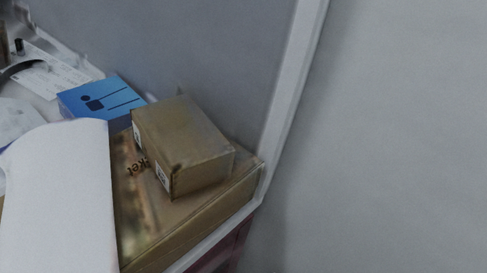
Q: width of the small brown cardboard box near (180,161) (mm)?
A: It measures about 97 mm.
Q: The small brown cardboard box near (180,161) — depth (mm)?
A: Estimated at 377 mm.
